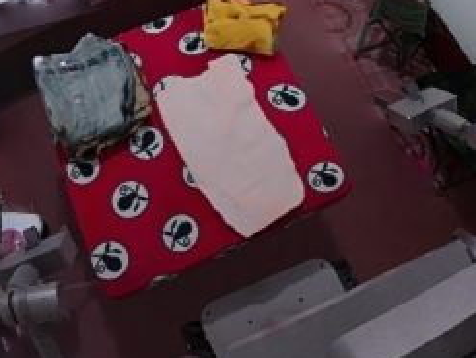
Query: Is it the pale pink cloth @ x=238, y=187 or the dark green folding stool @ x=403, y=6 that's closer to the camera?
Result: The pale pink cloth
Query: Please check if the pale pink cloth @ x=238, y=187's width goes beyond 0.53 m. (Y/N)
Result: N
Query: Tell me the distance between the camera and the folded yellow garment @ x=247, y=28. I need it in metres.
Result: About 1.37 m
